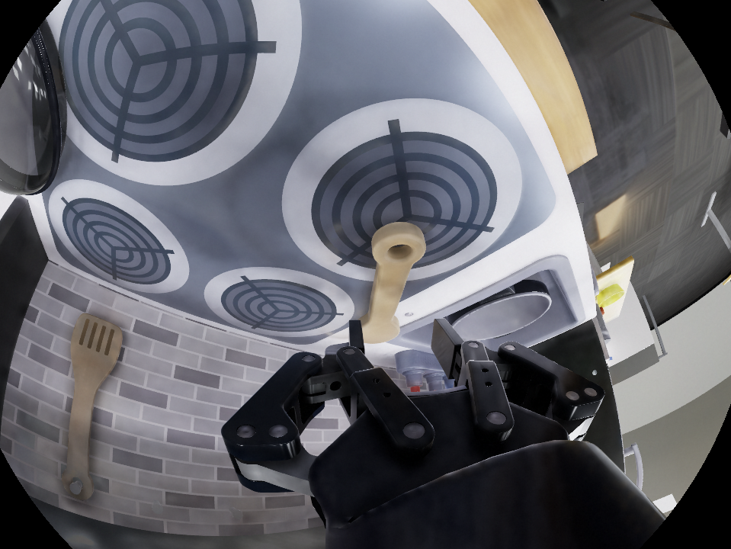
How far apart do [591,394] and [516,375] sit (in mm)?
48

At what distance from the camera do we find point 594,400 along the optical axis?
0.07 m

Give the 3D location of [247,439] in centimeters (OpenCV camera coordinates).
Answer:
(-3.3, 4.7, 6.3)

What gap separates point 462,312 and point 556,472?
243mm

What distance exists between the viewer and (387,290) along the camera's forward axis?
166 millimetres

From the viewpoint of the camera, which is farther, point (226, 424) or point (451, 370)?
point (451, 370)

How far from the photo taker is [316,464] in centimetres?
6.1

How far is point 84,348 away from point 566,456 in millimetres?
267

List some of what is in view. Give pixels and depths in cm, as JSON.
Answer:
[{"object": "wooden spatula", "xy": [97, 343], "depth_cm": 13.6}]

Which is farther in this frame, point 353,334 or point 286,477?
point 353,334

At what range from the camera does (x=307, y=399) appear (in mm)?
110

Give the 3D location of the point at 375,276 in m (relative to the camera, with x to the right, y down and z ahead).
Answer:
(0.006, 0.001, 0.162)

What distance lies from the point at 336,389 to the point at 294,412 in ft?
0.09

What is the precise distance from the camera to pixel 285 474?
61 millimetres

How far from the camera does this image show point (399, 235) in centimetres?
12.5

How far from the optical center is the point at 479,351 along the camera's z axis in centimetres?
11.8

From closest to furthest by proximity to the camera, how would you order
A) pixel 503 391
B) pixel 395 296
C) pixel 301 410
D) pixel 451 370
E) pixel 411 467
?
pixel 411 467 → pixel 503 391 → pixel 301 410 → pixel 451 370 → pixel 395 296

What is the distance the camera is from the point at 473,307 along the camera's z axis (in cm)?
25.0
